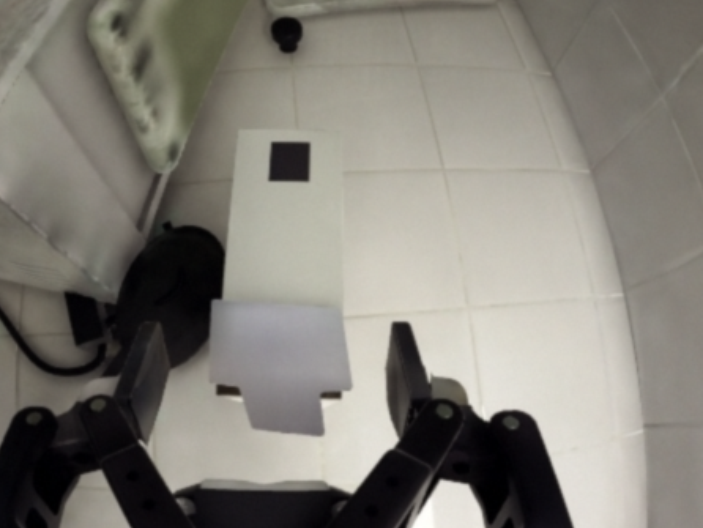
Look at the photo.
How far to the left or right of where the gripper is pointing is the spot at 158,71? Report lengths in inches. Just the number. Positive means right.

-2.7

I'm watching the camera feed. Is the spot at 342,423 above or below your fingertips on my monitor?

below

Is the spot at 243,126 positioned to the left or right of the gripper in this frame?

left

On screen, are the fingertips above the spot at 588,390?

yes

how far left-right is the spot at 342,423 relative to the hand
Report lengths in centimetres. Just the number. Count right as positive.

3.7

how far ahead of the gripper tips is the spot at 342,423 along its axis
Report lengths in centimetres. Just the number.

6.3

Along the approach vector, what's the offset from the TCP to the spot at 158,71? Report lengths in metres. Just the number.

0.120

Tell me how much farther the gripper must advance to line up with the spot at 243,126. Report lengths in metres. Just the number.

0.234

